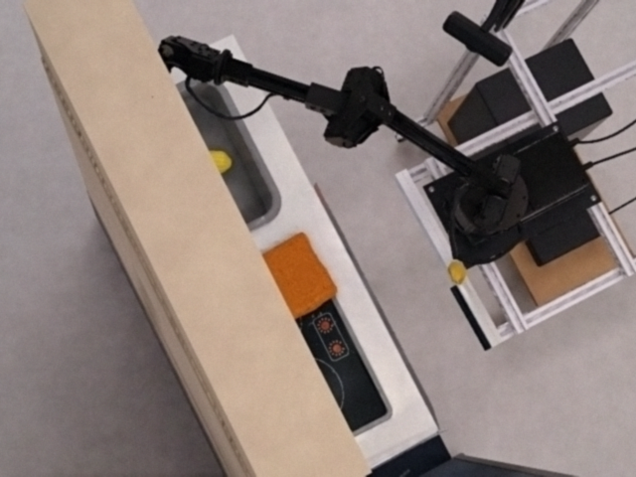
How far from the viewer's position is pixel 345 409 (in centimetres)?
177.8

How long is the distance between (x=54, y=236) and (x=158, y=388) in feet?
1.18

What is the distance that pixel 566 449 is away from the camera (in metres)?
2.49

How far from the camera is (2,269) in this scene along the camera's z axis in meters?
2.45

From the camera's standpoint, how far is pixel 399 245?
253.3 cm

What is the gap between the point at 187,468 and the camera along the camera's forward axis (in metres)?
2.41

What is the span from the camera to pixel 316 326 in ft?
5.89

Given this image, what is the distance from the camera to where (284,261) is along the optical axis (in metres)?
1.80

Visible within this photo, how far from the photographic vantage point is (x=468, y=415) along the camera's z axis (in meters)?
2.48

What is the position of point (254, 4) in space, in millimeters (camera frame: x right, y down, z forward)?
(-129, -479, 2597)

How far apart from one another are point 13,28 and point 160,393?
78.7 cm

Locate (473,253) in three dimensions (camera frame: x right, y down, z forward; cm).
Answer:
(22.8, 2.3, 186.3)

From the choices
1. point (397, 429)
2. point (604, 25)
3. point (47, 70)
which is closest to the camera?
point (47, 70)

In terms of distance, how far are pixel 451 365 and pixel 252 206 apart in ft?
2.53

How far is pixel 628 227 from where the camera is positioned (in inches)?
101.90

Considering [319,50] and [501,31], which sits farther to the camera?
[319,50]

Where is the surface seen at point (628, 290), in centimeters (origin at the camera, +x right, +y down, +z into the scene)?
(62.7, 10.5, 256.3)

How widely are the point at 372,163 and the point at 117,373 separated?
25.74 inches

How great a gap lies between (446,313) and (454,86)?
1.604ft

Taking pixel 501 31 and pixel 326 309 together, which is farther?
pixel 501 31

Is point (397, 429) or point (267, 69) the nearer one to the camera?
point (397, 429)

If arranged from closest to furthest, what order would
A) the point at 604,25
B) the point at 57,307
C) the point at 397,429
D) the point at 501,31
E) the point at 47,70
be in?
1. the point at 47,70
2. the point at 397,429
3. the point at 501,31
4. the point at 57,307
5. the point at 604,25

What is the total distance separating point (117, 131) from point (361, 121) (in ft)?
1.16
